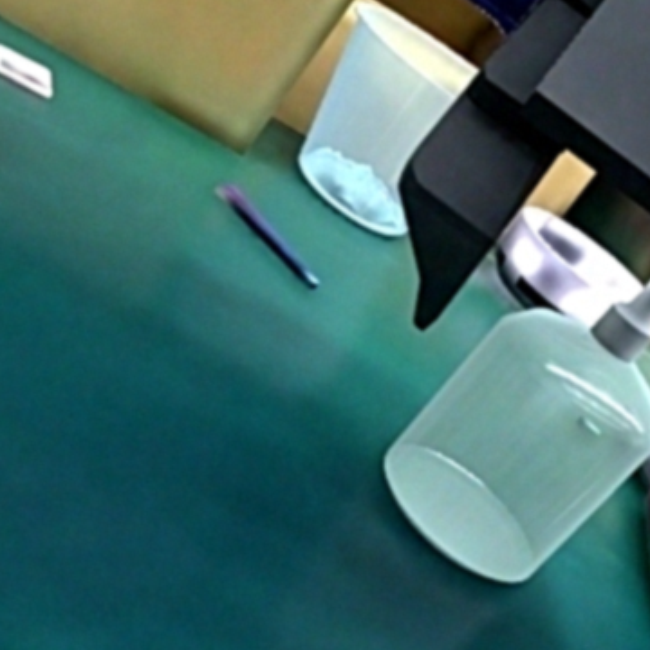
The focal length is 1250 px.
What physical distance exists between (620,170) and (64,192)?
0.173 meters

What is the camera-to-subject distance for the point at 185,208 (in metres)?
0.363

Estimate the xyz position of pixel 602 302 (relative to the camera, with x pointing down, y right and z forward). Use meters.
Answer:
(-0.008, 0.102, 0.469)

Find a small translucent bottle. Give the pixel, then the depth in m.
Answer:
[472, 452], 0.280 m

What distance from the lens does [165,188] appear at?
36.5 cm

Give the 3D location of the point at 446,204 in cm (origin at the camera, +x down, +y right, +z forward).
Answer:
(-2.0, 2.0, 21.1)

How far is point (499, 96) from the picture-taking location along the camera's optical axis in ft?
0.716

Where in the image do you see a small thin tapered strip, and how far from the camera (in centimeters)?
(251, 221), 38.0 centimeters

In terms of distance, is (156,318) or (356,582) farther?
(156,318)

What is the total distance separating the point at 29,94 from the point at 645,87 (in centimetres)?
21.4

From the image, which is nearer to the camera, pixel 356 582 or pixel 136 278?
pixel 356 582

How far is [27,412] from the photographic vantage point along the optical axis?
0.771 ft

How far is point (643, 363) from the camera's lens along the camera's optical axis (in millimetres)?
533

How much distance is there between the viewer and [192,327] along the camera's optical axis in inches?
12.02

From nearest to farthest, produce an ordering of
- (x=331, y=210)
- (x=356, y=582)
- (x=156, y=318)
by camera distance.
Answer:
(x=356, y=582)
(x=156, y=318)
(x=331, y=210)

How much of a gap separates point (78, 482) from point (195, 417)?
0.160ft

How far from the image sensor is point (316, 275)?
38.4cm

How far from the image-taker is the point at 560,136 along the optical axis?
191 millimetres

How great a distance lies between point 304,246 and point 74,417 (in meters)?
0.166
